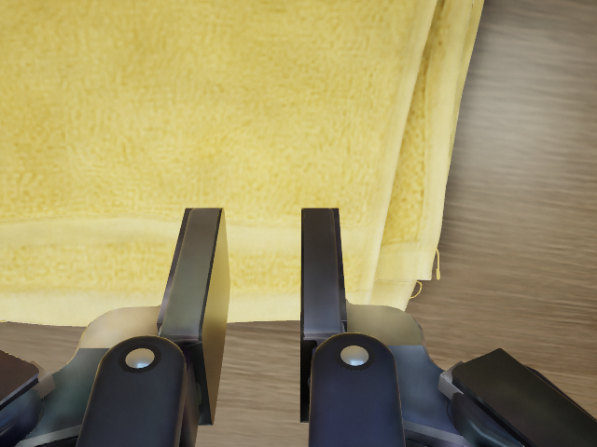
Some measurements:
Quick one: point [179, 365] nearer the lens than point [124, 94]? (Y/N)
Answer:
Y.
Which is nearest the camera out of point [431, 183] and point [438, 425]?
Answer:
point [438, 425]
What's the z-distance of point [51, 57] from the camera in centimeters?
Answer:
18.4
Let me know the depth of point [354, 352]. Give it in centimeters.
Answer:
9.5
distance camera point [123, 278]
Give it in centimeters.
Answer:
22.3
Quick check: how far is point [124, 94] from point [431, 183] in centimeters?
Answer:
9.5
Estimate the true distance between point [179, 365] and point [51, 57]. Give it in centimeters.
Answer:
12.0
